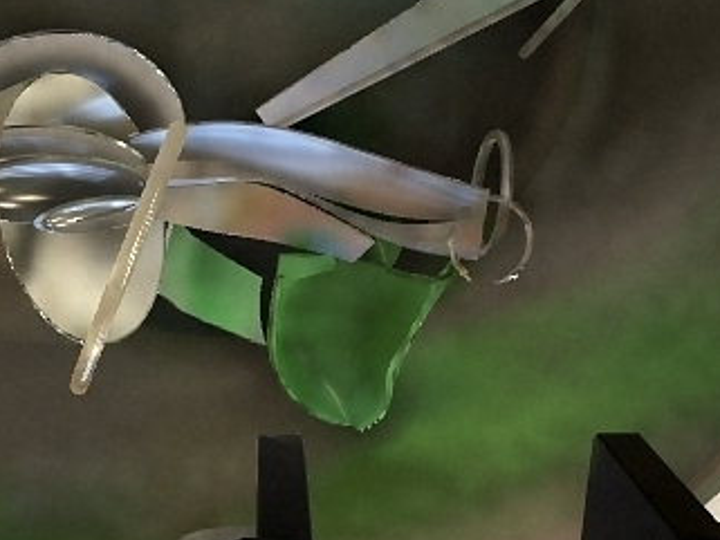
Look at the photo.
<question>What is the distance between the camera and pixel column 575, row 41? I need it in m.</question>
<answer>0.248 metres</answer>
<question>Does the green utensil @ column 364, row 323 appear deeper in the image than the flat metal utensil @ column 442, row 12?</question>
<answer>yes</answer>
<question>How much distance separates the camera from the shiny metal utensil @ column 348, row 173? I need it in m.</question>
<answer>0.222 metres</answer>
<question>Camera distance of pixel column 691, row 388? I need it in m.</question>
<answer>0.205 metres</answer>
